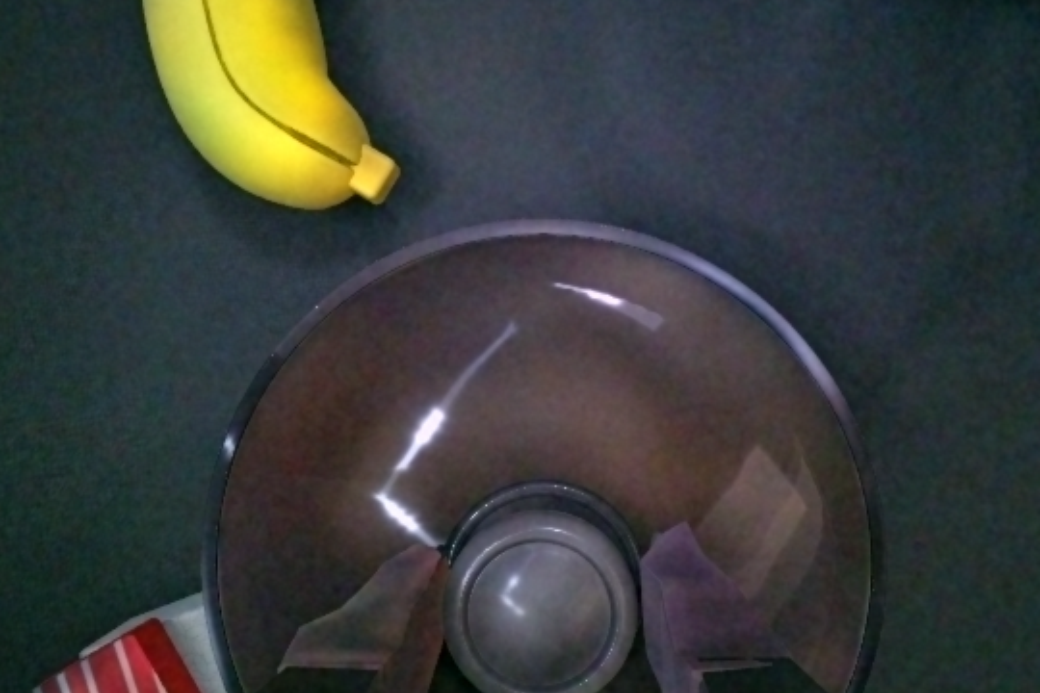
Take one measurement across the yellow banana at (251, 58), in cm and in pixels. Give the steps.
Actual span ≈ 3.5 cm
Endpoints: (162, 85), (321, 38)
Apparent span = sqrt((321 - 162)^2 + (85 - 38)^2) = 166 px
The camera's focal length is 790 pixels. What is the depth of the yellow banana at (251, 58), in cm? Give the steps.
Distance = focal length * actual span / apparent span = 790 * 3.5 / 166 = 16.7 cm
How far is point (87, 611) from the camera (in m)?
0.197
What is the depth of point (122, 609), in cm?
19.7
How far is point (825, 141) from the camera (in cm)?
19.8
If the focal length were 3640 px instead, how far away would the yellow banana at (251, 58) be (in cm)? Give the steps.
Distance = focal length * actual span / apparent span = 3640 * 3.5 / 166 = 76.7 cm
